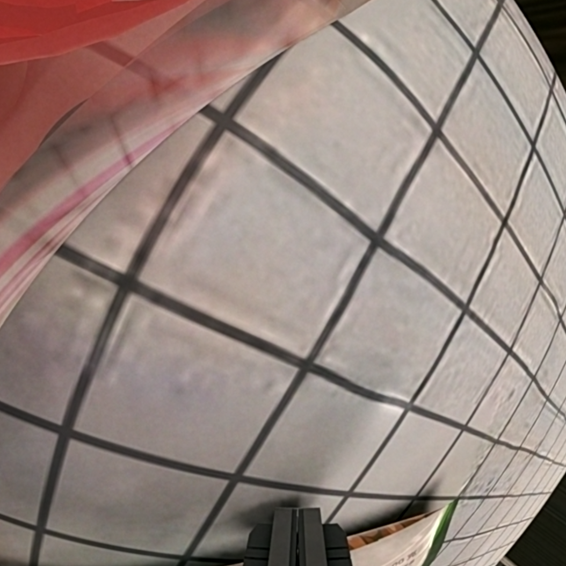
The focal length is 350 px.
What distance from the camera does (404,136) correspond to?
0.275ft

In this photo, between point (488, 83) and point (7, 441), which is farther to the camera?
point (488, 83)

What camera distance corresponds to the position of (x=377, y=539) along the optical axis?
10.4cm

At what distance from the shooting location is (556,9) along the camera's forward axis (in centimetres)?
28.9

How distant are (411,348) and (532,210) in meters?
0.081

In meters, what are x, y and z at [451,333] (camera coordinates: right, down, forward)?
(0.057, 0.017, 0.109)

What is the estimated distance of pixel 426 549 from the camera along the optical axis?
0.121 meters

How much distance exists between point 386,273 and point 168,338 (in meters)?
0.057

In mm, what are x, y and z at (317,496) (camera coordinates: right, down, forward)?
(11, 71, 102)

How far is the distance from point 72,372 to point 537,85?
0.614 ft

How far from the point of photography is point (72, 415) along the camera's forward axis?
65 mm

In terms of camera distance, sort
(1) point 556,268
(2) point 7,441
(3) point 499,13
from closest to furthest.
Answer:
(2) point 7,441, (3) point 499,13, (1) point 556,268

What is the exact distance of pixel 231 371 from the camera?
7.9 cm

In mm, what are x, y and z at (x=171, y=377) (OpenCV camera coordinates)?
(-25, 21, 74)

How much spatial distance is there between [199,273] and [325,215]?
0.031 m

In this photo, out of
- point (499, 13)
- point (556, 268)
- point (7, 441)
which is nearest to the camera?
point (7, 441)

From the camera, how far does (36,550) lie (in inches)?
2.57

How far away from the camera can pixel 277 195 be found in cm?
7.4

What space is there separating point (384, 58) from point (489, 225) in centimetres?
6.6

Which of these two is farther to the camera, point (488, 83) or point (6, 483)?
point (488, 83)

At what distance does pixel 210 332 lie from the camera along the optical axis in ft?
0.246

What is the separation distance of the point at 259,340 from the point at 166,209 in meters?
0.036

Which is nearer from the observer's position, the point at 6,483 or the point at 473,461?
the point at 6,483
